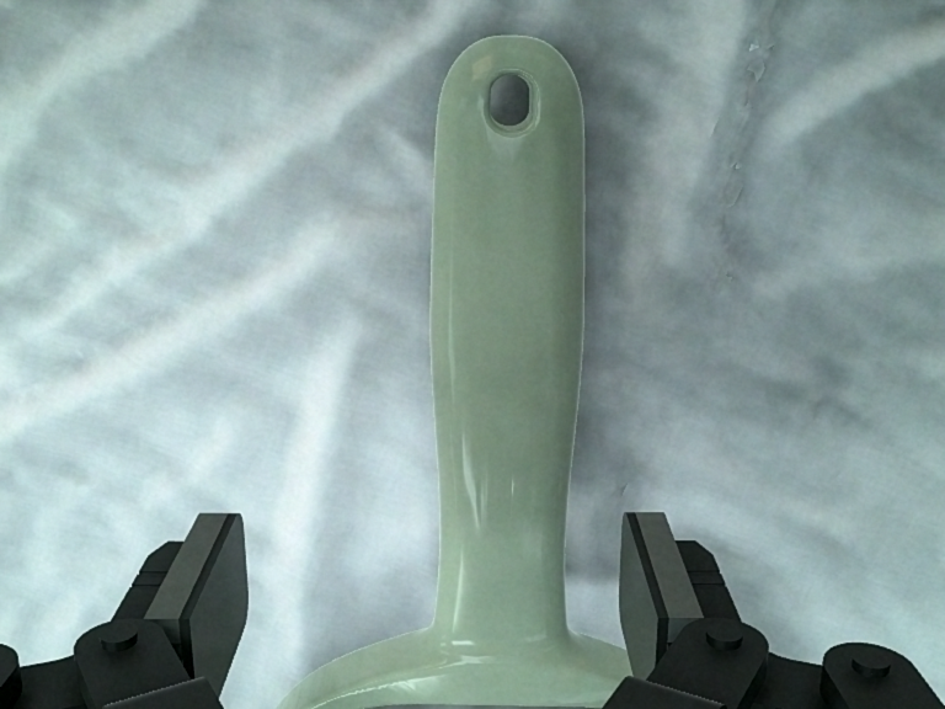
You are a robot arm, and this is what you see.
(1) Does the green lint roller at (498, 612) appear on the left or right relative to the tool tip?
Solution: right
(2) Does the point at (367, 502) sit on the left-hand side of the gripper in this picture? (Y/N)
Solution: Y
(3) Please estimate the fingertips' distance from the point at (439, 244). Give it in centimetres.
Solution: 5.9
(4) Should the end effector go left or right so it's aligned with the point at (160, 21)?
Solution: left
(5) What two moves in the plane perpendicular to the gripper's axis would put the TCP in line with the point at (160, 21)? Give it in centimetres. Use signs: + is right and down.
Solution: (-5.6, -8.9)
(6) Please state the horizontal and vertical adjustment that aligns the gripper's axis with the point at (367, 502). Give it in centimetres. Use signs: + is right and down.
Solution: (-1.8, 1.8)
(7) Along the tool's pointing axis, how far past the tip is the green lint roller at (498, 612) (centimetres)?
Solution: 1.5
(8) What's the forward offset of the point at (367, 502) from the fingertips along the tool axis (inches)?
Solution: 2.4
